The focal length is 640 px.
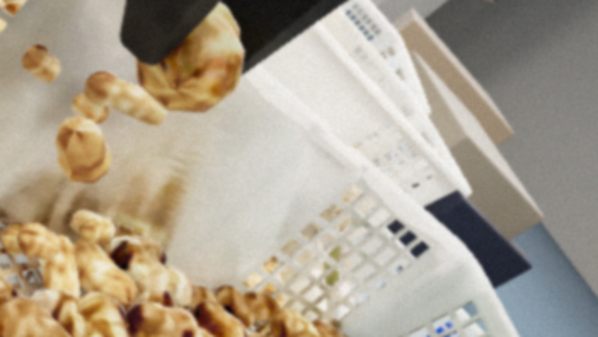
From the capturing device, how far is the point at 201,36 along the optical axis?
0.146m

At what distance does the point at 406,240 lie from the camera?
5.022 feet

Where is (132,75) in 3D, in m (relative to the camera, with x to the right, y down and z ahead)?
(-0.092, -0.052, 0.344)

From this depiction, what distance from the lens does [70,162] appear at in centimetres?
17.2

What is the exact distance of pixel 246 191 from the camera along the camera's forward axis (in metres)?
0.405

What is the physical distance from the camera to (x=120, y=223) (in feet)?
1.282

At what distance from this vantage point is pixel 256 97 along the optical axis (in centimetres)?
37.4

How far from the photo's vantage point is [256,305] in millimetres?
426

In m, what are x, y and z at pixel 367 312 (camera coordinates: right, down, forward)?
(0.046, 0.104, 0.486)

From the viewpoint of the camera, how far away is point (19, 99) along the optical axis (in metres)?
0.327

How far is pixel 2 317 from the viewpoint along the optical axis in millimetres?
274

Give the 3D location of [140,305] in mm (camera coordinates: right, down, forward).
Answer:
(-84, 73, 331)
